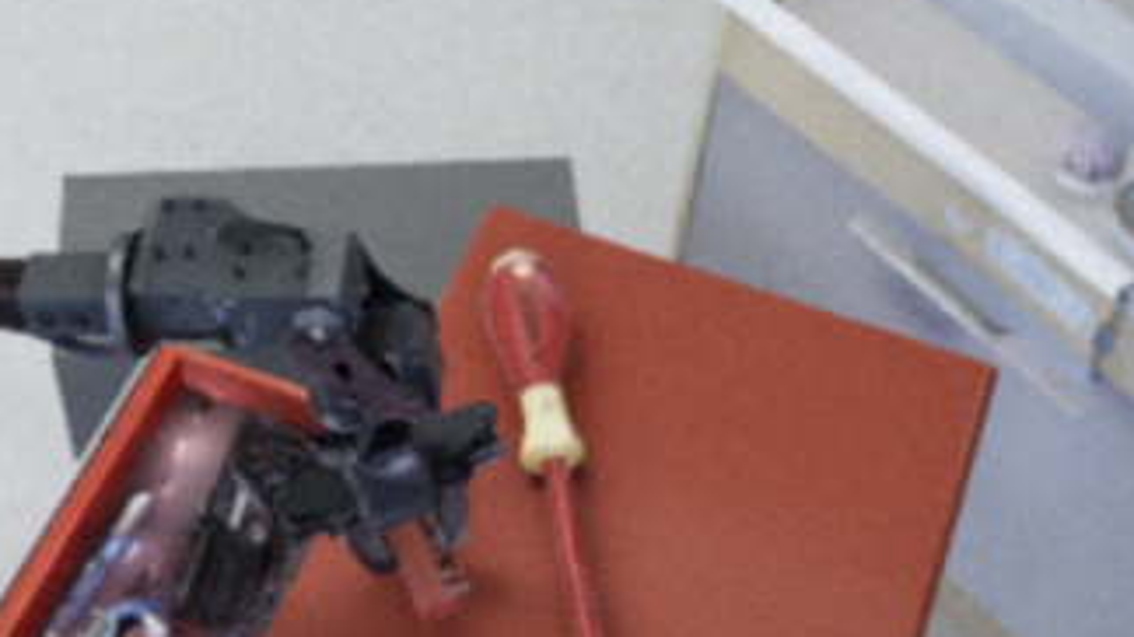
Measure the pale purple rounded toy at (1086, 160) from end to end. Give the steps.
Actual span ≈ 6.4 cm
Opposite edges: (1086, 115), (1086, 191)
Apparent span = 191 − 115 = 76 px
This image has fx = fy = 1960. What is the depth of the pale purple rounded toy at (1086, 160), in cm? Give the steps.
Distance from the camera = focal length × actual span / apparent span = 1960 × 6.4 / 76 = 165.1 cm
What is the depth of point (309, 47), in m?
2.513
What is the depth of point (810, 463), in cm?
90.8
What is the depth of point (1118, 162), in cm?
163.5
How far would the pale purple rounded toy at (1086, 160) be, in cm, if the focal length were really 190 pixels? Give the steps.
Distance from the camera = focal length × actual span / apparent span = 190 × 6.4 / 76 = 16.0 cm
